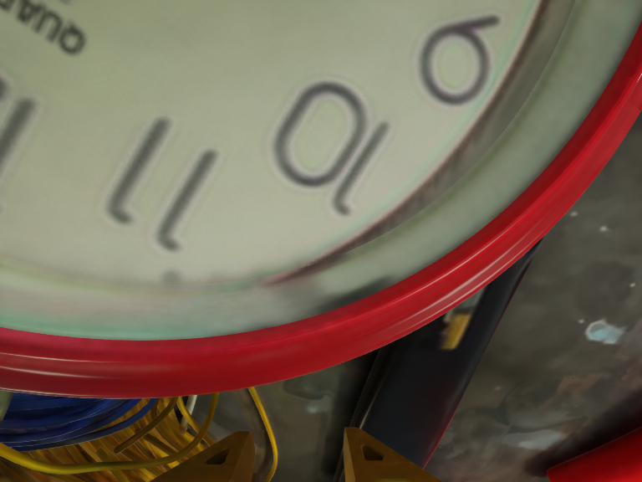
1. Are the camera and point (43, 442) separated by more than 6.5 centimetres?
yes
2. What's the distance to point (450, 319) from the camera position?
around 13.2 centimetres
3. Camera distance of point (242, 378)?
around 7.5 centimetres
4. Camera distance of point (628, 56)?
around 7.8 centimetres
5. depth from camera for point (303, 373)
around 7.8 centimetres
